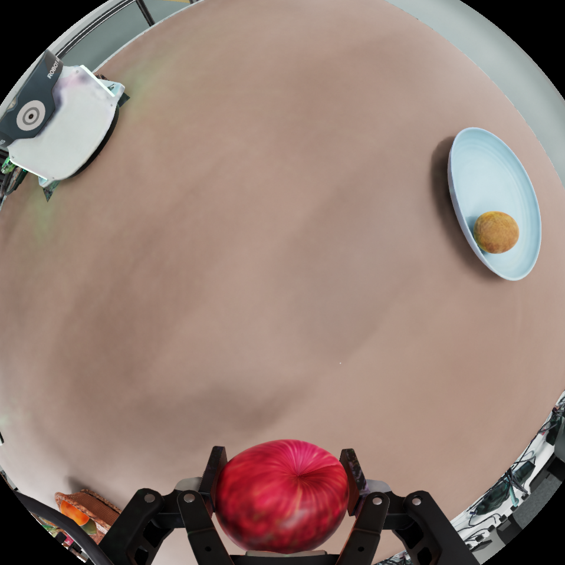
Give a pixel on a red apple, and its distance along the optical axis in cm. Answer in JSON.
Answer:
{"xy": [305, 495], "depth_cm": 6.8}

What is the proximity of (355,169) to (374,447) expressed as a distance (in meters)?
0.313

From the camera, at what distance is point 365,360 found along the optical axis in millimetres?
213

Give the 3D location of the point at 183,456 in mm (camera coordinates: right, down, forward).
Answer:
(-125, 218, 217)

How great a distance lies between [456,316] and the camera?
21.1 cm

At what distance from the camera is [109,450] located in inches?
8.62

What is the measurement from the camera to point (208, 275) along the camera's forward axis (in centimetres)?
21.2

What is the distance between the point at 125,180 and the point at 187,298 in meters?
0.162

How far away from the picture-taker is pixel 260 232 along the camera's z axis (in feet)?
0.690

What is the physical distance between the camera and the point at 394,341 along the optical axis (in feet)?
0.695

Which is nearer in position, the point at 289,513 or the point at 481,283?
the point at 289,513

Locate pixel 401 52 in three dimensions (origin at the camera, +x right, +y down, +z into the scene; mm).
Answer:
(183, -361, 202)

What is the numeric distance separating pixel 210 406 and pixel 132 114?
1.227ft

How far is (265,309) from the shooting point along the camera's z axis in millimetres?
212

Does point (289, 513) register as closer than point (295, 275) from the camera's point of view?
Yes

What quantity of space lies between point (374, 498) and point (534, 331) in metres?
0.392

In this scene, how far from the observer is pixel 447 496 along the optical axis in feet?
0.716
